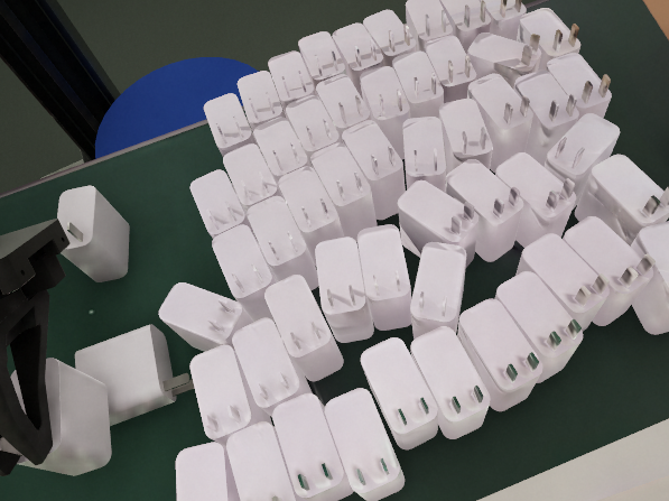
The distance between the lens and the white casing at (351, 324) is 349 mm.
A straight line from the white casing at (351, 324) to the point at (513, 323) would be 97 mm long.
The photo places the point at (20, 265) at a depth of 227 mm.
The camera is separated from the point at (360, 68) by 423 mm.
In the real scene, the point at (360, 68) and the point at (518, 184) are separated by 153 mm, point to point.
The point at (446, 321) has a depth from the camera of 319 mm.
